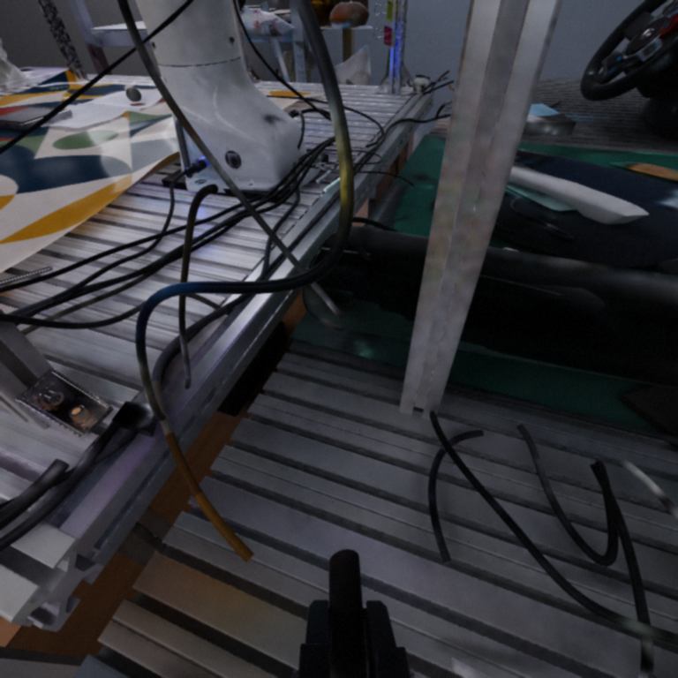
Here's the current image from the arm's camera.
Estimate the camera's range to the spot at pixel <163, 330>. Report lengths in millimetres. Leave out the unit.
320

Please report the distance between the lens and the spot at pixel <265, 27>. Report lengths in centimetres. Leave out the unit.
115.6

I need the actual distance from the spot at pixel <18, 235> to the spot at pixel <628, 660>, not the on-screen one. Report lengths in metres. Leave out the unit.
0.682

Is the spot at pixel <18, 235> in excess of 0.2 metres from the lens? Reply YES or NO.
YES

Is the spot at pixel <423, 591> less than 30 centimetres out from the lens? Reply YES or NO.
YES

